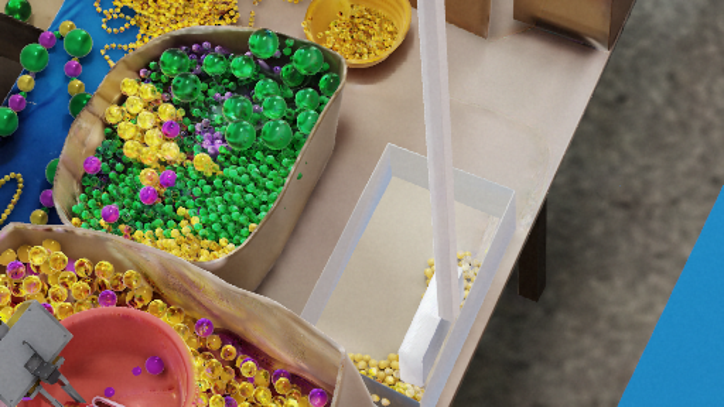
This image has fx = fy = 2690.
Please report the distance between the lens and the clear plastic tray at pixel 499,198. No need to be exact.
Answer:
4.4 meters
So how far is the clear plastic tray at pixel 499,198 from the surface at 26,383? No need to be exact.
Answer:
0.9 meters
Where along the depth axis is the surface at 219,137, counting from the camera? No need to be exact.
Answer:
4.4 meters
